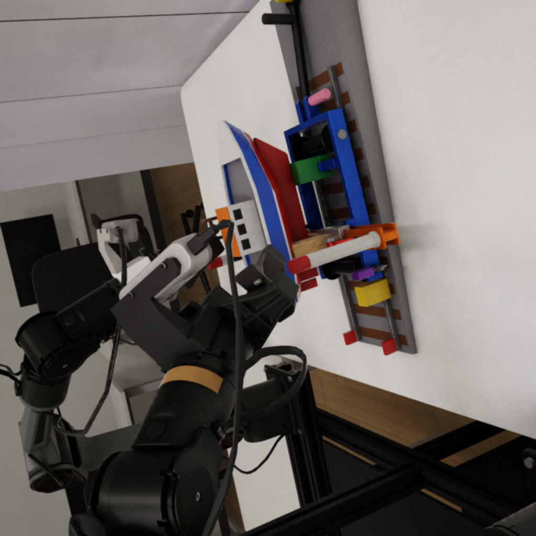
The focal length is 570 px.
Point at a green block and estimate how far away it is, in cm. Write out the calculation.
Location: (301, 172)
Opposite edges: (309, 158), (314, 180)
Span in the image = √((314 − 309)² + (180 − 158)²) = 23 px
True span ≈ 2.8 cm
Distance = focal length × true span ÷ span in the image = 570 × 2.8 ÷ 23 = 69.4 cm
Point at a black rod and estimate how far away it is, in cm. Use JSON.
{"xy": [293, 7], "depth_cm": 69.9}
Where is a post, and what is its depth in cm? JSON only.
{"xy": [325, 253], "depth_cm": 57.1}
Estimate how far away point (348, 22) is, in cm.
65.8
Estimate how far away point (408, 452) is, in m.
0.806
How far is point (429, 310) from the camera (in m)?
0.669
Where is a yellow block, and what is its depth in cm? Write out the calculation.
Location: (377, 288)
Opposite edges: (357, 297), (388, 288)
Span in the image = √((388 − 357)² + (297 − 288)²) = 32 px
True span ≈ 4.1 cm
Distance = focal length × true span ÷ span in the image = 570 × 4.1 ÷ 32 = 73.0 cm
